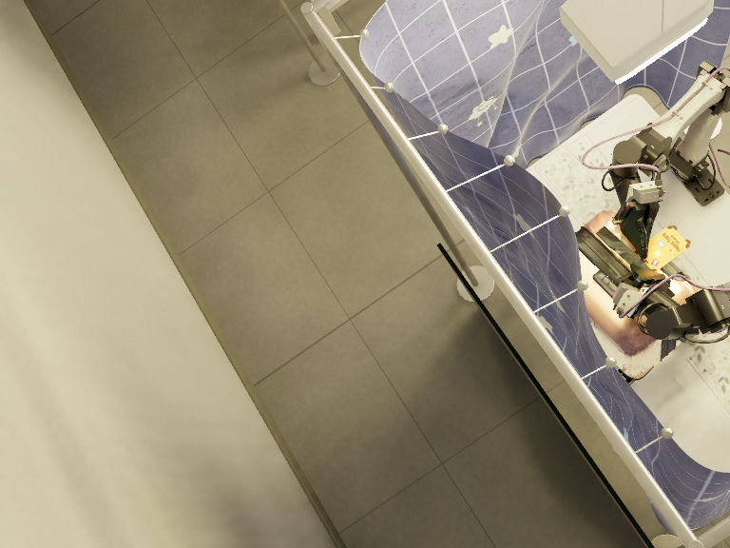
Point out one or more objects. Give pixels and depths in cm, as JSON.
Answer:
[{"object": "luggage tag", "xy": [663, 242], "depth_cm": 218.5}]

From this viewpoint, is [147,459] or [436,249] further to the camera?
[436,249]

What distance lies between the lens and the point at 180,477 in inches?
94.62

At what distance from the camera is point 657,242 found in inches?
86.09

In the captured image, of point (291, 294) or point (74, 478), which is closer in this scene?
point (74, 478)

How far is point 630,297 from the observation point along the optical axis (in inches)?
79.05

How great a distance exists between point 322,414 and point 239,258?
2.214 ft

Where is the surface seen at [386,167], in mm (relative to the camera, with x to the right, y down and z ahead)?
(78, -386, 3663)

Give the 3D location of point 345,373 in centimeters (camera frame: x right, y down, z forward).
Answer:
(-6.8, 34.5, 349.5)

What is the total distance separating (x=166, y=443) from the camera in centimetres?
246.3

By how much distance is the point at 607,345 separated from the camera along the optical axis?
2.295 meters

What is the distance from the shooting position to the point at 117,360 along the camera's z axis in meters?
2.519

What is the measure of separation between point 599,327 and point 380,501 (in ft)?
4.536

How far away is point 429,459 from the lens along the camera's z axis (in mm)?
3339

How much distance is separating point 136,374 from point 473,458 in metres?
1.238

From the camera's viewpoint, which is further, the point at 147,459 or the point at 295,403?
the point at 295,403

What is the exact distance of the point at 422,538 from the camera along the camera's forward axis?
10.749ft

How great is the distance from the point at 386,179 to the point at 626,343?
1.644 m
